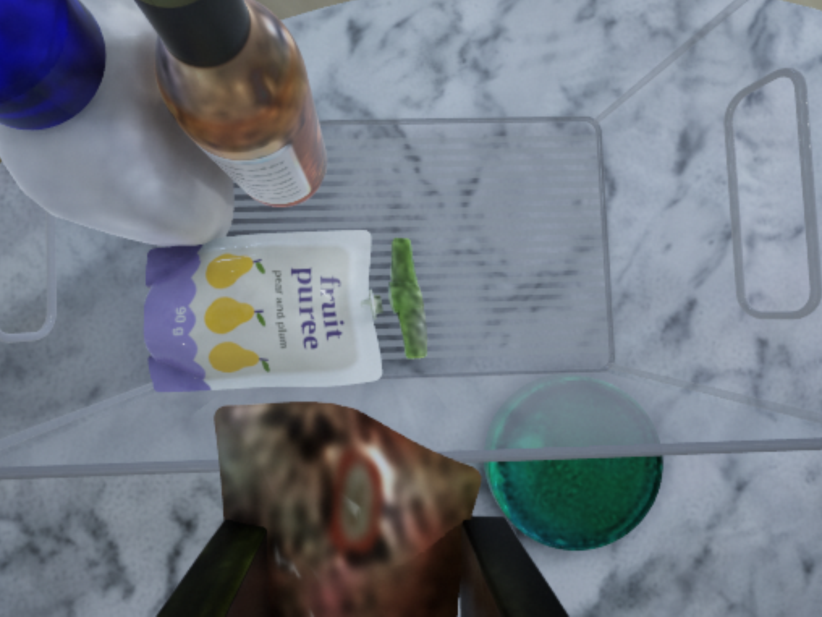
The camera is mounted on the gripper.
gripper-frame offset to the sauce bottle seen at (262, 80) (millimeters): left by 31, up by 107 and forward by 61
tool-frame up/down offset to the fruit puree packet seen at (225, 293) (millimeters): up by 47
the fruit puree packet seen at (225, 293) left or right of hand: left
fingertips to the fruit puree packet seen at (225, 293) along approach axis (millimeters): 139
